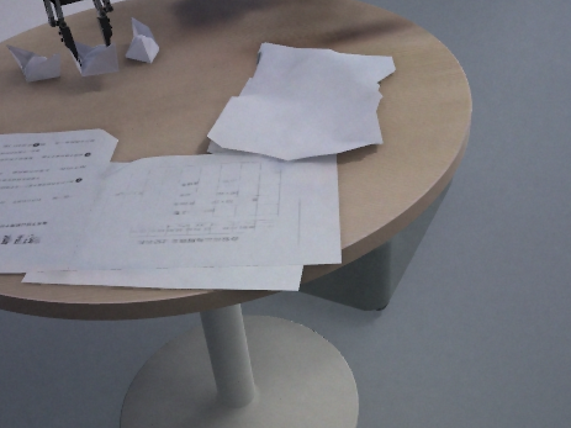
- What is the depth value of the point at (175, 62), in centimetres?
- 113.0 centimeters
- Camera-wise, the creased sheet at (337, 91) or the white printed sheet at (174, 227), which is closer?
- the white printed sheet
- closest to cam between the point at (121, 253) and the point at (143, 32)?
- the point at (121, 253)
